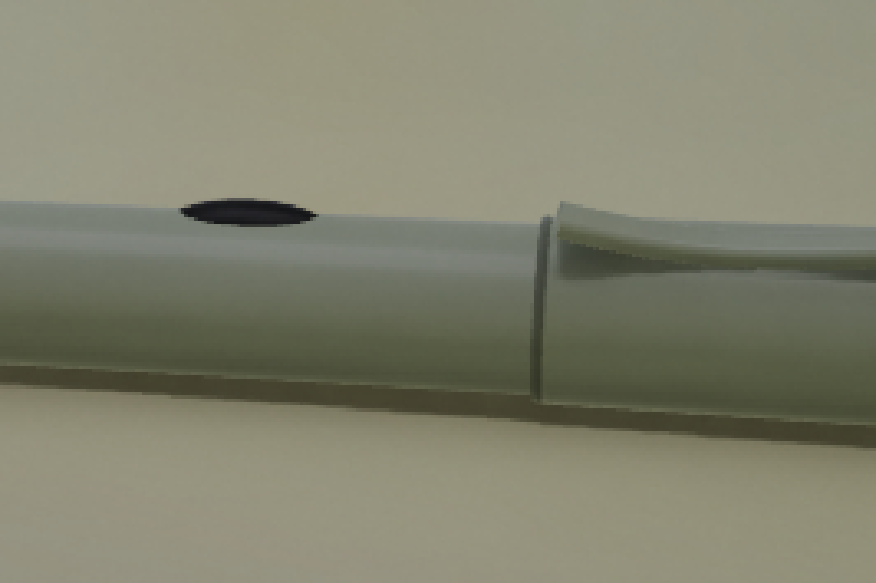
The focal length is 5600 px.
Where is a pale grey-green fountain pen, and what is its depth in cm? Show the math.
Pixel: (564, 324)
Opposite edges: (246, 378), (253, 197)
Size in the image = √((253 − 246)² + (378 − 197)²) = 181 px
Actual size ≈ 1.3 cm
Depth = focal length × actual size / size in the image = 5600 × 1.3 / 181 = 40.2 cm
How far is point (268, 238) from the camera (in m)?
0.39
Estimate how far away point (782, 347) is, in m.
0.39
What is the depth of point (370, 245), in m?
0.39
